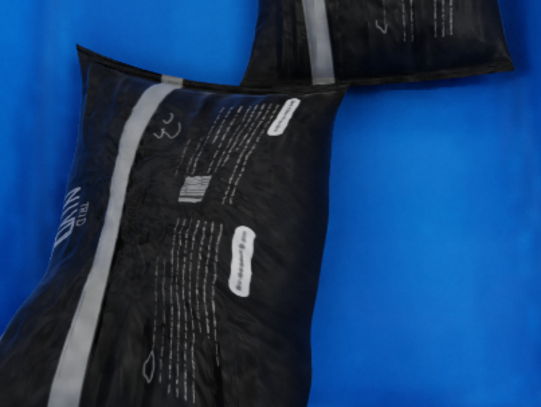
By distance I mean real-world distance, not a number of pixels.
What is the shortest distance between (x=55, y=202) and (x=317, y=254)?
98 mm

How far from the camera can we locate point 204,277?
184 millimetres

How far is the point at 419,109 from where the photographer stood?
0.249 m

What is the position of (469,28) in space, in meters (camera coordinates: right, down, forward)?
(0.066, -0.058, 0.229)

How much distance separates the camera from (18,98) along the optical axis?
0.253 m

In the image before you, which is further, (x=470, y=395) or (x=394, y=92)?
(x=394, y=92)

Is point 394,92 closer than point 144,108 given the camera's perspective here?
No

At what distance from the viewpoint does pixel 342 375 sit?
0.221 m

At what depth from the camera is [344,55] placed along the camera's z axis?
0.238 meters

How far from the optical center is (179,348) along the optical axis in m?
0.176

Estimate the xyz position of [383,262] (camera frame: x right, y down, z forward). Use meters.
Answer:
(0.037, 0.020, 0.231)

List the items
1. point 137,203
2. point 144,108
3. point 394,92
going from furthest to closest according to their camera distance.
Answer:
point 394,92 → point 144,108 → point 137,203

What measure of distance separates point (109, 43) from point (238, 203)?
0.106 m

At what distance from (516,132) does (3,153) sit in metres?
0.172

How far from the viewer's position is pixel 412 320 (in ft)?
0.735

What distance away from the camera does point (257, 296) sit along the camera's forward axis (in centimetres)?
18.6

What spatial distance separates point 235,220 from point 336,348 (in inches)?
2.34

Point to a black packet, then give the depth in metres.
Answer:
(204,192), 0.197 metres
